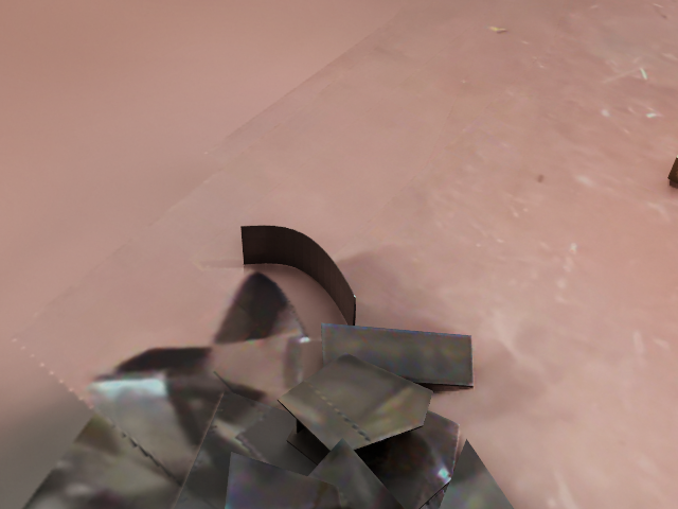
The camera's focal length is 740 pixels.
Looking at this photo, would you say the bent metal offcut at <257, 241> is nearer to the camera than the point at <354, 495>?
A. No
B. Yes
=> A
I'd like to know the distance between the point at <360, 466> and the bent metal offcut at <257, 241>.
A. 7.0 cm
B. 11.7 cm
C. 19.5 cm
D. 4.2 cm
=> B
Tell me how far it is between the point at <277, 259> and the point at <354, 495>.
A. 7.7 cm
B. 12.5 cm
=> B
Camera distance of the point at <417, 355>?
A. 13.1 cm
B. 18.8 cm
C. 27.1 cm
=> C
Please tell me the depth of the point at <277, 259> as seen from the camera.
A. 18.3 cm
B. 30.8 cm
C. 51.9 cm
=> B
